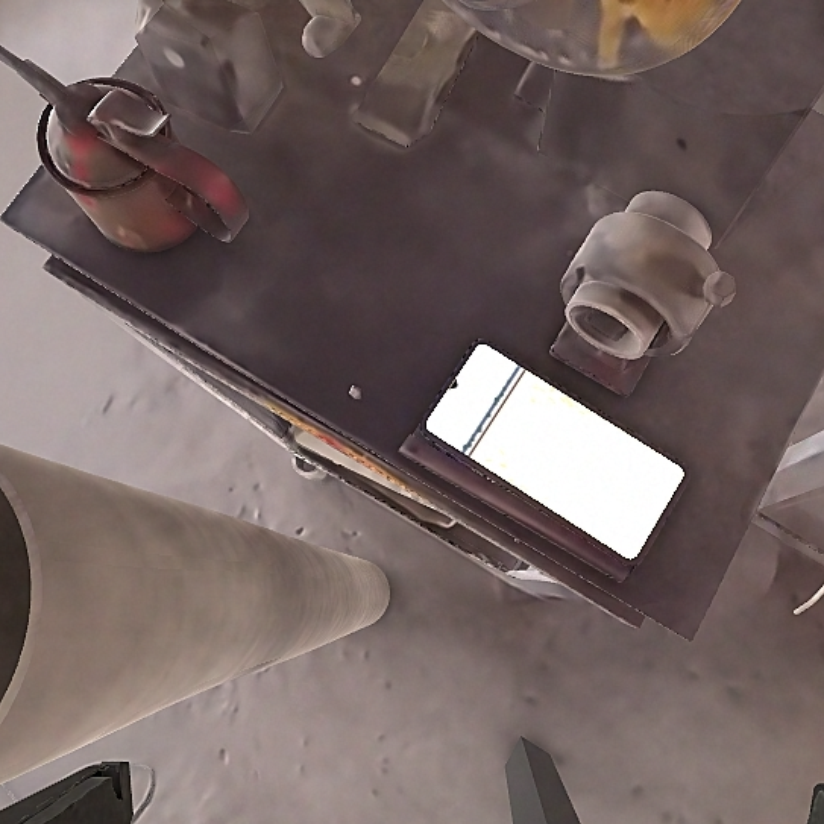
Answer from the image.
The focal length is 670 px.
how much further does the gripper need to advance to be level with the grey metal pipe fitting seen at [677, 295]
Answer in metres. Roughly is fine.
0.26 metres.
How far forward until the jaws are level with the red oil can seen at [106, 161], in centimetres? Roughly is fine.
32 centimetres.
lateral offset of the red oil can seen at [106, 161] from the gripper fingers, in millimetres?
Left 203 millimetres.
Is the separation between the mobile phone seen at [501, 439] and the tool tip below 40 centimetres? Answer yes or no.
Yes.
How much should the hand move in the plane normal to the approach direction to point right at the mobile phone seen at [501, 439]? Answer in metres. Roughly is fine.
Right 0.02 metres, down 0.04 metres.
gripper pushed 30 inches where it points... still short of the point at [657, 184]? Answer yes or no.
No.
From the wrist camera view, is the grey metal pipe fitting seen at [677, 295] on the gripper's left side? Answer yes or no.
No.
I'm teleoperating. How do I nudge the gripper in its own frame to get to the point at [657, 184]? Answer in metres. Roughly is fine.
Right 0.12 metres, up 0.11 metres, forward 0.39 metres.
